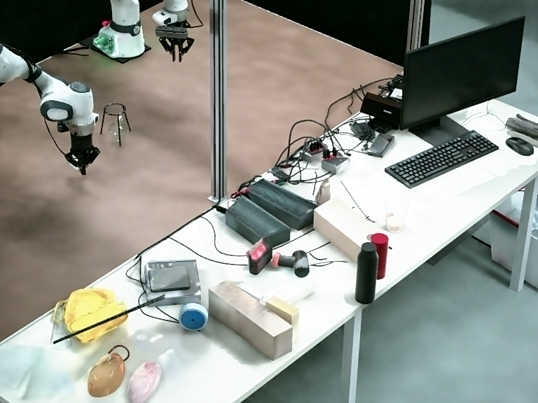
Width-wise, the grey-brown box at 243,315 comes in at 0.12 m.
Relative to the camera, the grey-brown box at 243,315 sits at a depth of 4.21 m.
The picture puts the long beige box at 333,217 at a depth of 4.66 m.
